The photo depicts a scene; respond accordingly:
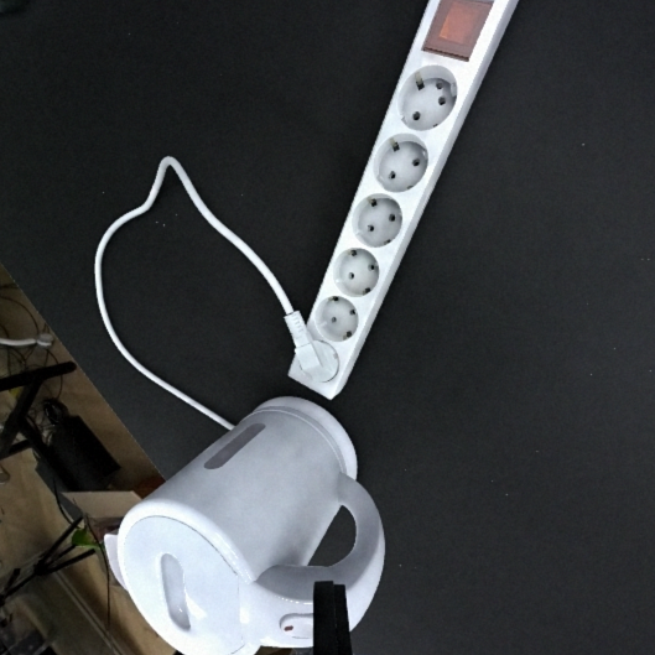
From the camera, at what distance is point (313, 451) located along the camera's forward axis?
0.983ft

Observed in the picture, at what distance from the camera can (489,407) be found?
30.4cm

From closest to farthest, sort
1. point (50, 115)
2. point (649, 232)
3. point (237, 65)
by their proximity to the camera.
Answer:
point (649, 232)
point (237, 65)
point (50, 115)

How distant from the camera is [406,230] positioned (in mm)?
267

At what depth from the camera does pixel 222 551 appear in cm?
20.0

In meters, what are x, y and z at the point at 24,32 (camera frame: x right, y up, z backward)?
(-0.360, 0.348, -0.417)

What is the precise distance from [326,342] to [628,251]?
228mm

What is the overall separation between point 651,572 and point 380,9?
49.6 cm

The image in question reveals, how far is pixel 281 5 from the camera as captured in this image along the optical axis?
30.8 centimetres

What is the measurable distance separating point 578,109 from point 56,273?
0.595 metres

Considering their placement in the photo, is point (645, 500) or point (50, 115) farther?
point (50, 115)

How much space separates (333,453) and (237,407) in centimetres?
14.1

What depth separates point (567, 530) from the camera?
0.978ft

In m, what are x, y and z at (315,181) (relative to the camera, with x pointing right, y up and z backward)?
(-0.012, 0.132, -0.324)

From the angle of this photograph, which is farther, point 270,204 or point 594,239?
point 270,204

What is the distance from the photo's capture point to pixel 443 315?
30.4cm

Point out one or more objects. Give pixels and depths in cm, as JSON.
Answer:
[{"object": "white power strip", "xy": [478, 25], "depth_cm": 22.9}, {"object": "white power cord", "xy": [199, 203], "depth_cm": 29.2}, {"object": "white electric kettle", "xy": [217, 556], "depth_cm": 20.1}]

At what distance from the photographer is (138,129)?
15.10 inches
